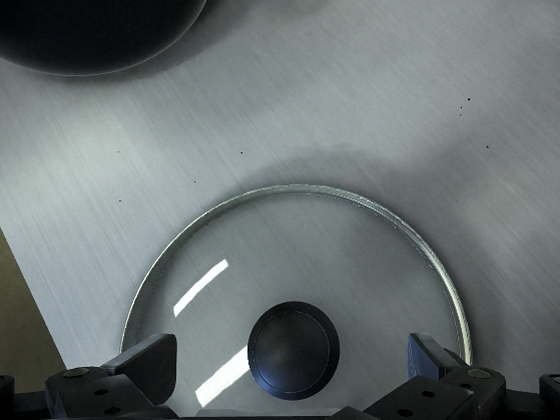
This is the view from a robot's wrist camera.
In camera coordinates, the surface at (243, 20) has a depth of 36.9 cm.
Between the surface at (85, 100) and the surface at (301, 181), the lens is nearest to the surface at (301, 181).
Measured in 3D, the distance from the surface at (243, 20) to the surface at (85, 100) is 16.7 cm.
In the real scene, the surface at (62, 383) and the surface at (176, 110) are separated by 28.6 cm, point to point.
The estimated depth of the surface at (247, 40) from the camera is 36.1 cm.
Checking the surface at (229, 145) against the surface at (62, 383), the farther from the camera turns out to be the surface at (229, 145).
